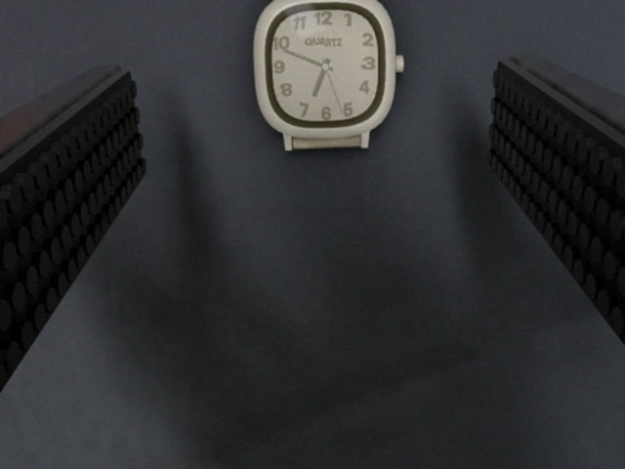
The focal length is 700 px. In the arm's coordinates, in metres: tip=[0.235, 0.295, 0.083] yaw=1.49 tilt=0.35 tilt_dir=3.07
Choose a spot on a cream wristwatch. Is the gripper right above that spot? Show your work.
Cream wristwatch: pixel (323, 43)
Where the gripper would land: (315, 130)
Gap right in the image ≈ 0.002 m
Gap up in the image ≈ 0.019 m
Image right, in the arm's axes = (cos(yaw), sin(yaw)) = (cos(1.49), sin(1.49)) = (0.081, 0.997)
Image up, in the arm's axes = (-sin(yaw), cos(yaw)) = (-0.997, 0.081)
Move = gap right × image right + gap up × image up = 0.002 × (0.081, 0.997) + 0.019 × (-0.997, 0.081) = (-0.019, 0.004) m
Target = tip + move = (0.235, 0.295) + (-0.019, 0.004) = (0.216, 0.299) m
Length of the move = √((-0.019)² + 0.004²) = 0.019 m
Lined up (within 0.02 m)? 0.019 < 0.02, so yes
